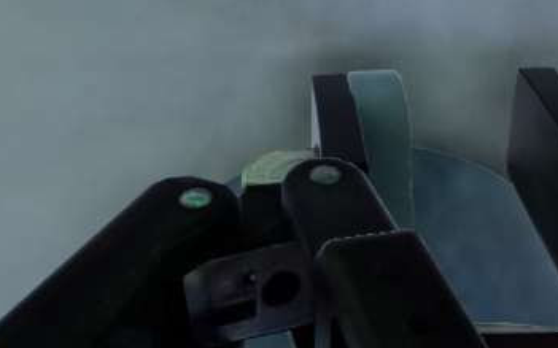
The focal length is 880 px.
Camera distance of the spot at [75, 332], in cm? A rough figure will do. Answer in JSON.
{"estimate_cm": 9}

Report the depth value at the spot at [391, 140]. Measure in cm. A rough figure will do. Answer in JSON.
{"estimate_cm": 15}

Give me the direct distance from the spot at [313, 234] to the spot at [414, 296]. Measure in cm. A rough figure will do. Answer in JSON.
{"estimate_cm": 2}

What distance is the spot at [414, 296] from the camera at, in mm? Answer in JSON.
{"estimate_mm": 93}

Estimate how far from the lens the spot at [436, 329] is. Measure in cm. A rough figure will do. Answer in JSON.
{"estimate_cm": 9}

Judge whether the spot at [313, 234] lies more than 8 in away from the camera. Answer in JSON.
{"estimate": false}

